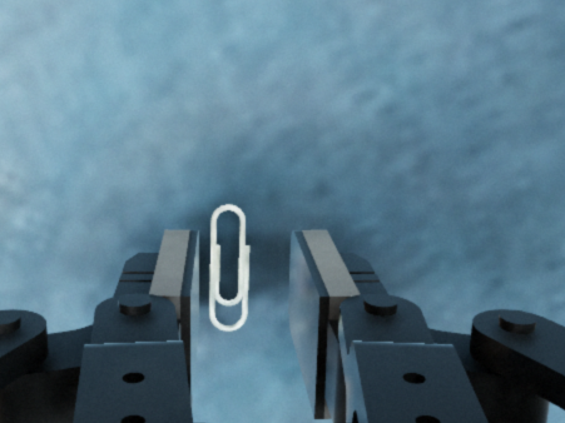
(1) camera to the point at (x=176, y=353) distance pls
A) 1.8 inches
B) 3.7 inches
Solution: B) 3.7 inches
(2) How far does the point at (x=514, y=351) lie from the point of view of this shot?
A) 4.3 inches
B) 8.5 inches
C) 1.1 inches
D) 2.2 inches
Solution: A) 4.3 inches
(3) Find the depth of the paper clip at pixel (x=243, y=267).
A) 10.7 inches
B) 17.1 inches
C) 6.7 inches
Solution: C) 6.7 inches
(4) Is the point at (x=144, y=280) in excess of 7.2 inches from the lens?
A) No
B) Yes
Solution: A) No
